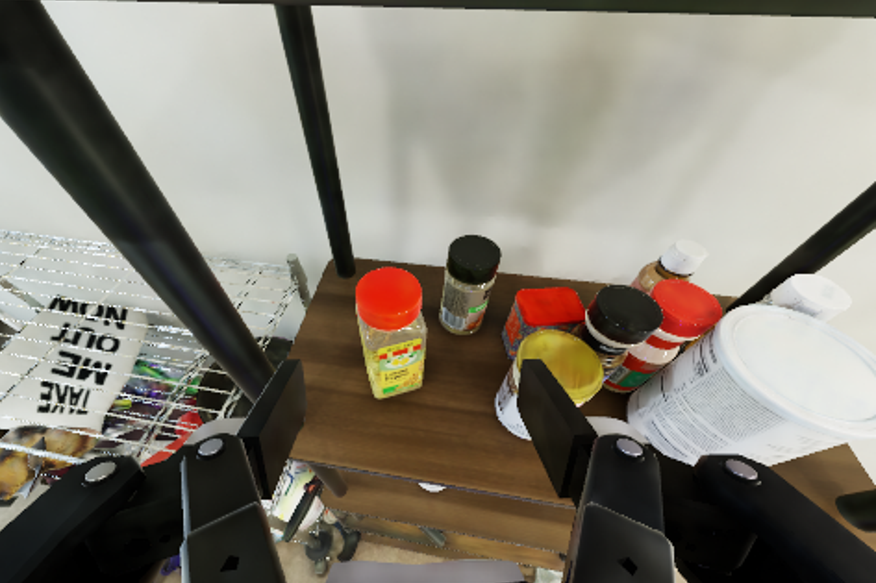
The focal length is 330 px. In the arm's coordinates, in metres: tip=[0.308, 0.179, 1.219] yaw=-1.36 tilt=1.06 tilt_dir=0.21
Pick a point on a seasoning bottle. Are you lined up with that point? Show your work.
Seasoning bottle: pixel (393, 363)
Spot straight below the gripper: (406, 553)
Gap right in the image ≈ -0.012 m
Gap up in the image ≈ 0.095 m
Image right, in the arm's axes = (cos(yaw), sin(yaw)) = (cos(-1.36), sin(-1.36)) = (0.209, -0.978)
Image up, in the arm's axes = (-sin(yaw), cos(yaw)) = (0.978, 0.209)
Move = gap right * image right + gap up * image up = -0.012 * (0.209, -0.978) + 0.095 * (0.978, 0.209) = (0.090, 0.032) m
Goal = tip + move = (0.308, 0.179) + (0.090, 0.032) = (0.398, 0.211) m
Distance to move = sqrt(0.090^2 + 0.032^2) = 0.096 m
Lined up (within 0.02 m)? 0.096 >= 0.02, so no
